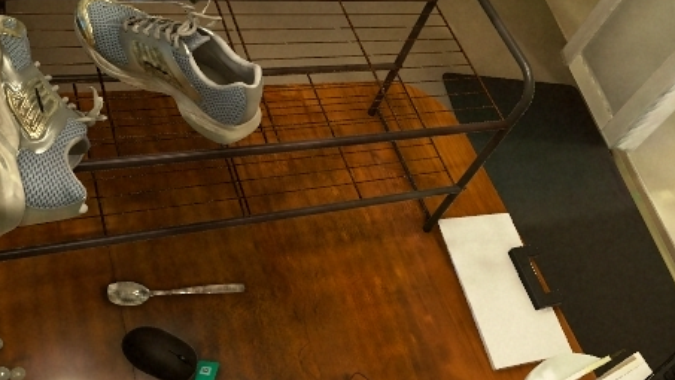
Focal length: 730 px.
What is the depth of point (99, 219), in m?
1.144
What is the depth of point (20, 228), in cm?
109.0
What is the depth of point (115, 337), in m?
1.041
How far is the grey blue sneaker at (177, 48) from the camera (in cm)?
91.8
